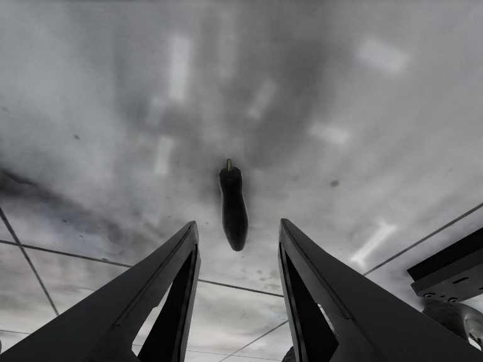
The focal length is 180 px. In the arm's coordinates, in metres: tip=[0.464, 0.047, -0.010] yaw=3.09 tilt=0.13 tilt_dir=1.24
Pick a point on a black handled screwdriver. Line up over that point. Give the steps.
Black handled screwdriver: pixel (231, 212)
Where the gripper would land: (238, 185)
Offset right in the image ~ -0.006 m
Offset up in the image ~ -0.024 m
Image right, in the arm's axes = (cos(yaw), sin(yaw)) = (cos(3.09), sin(3.09)) = (-0.999, 0.052)
Image up, in the arm's axes = (-sin(yaw), cos(yaw)) = (-0.052, -0.999)
Move = offset right * image right + offset up * image up = -0.006 * (-0.999, 0.052) + (-0.024) * (-0.052, -0.999) = (0.007, 0.024) m
Goal = tip + move = (0.464, 0.047) + (0.007, 0.024) = (0.471, 0.071) m
Length of the move = sqrt(0.007**2 + 0.024**2) = 0.025 m
Lined up before the move (within 0.02 m)? 0.025 >= 0.02, so no
